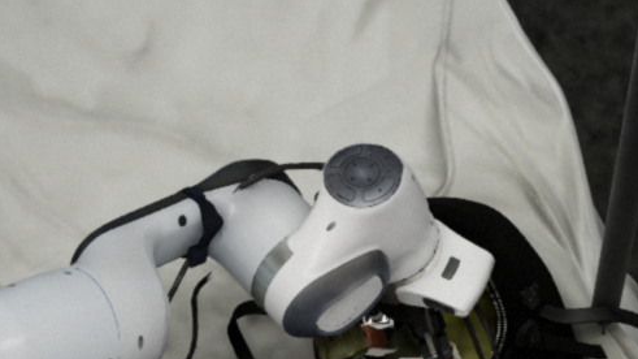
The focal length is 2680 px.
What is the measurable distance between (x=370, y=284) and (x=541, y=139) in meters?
0.507

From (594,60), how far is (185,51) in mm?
973

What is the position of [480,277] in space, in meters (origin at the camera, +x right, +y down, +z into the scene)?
(0.147, 0.089, 2.439)

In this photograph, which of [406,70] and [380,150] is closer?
[380,150]

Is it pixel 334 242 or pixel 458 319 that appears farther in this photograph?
pixel 458 319

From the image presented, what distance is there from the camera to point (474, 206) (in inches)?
107.18

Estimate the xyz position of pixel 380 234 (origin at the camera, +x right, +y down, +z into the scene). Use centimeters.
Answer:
(5.4, 4.8, 235.1)

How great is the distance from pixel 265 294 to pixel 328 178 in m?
0.118

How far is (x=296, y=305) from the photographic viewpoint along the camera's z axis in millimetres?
2342

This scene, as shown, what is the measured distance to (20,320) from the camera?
2.129m

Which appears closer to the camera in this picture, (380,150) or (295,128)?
(380,150)

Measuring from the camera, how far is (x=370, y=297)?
7.800 feet

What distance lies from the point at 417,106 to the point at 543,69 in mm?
139

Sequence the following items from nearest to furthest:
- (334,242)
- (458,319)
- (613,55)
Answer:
(334,242) → (458,319) → (613,55)

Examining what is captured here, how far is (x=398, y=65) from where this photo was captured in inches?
112.52

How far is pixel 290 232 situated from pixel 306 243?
25 mm

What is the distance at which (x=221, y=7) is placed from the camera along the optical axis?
2888mm

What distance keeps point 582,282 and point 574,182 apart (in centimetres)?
11.5

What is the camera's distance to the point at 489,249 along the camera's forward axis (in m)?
2.642

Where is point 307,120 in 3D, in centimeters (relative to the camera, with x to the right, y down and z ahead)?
(-1.2, -6.3, 284.5)

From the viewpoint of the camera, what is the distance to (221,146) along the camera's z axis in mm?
2843

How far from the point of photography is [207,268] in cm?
280.8

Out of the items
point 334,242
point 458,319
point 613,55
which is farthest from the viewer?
point 613,55
